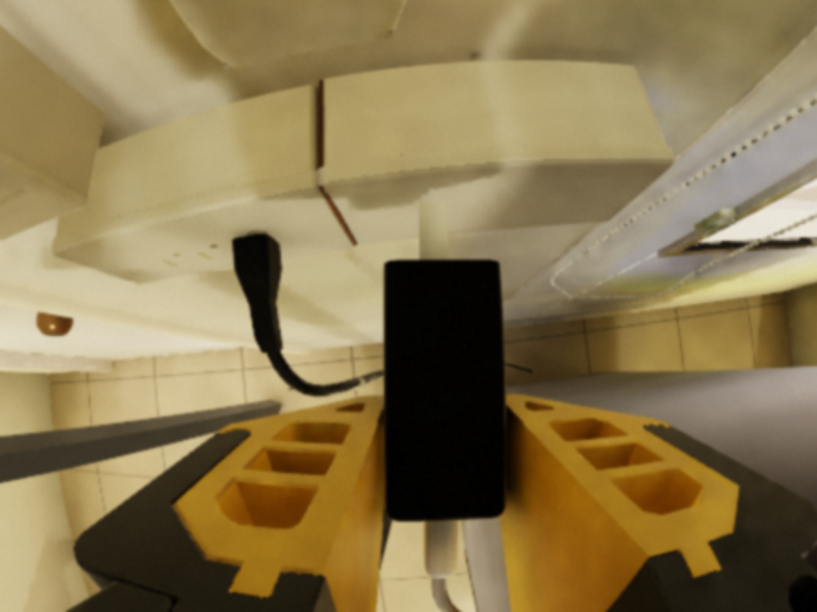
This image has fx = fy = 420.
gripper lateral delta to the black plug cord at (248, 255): Left 0.068 m
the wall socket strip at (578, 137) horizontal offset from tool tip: Right 0.049 m
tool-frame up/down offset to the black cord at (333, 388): Down 0.067 m
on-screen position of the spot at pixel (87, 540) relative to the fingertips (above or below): Below
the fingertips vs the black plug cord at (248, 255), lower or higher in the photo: Lower
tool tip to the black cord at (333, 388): 0.131 m
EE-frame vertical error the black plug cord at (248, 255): Up 0.016 m
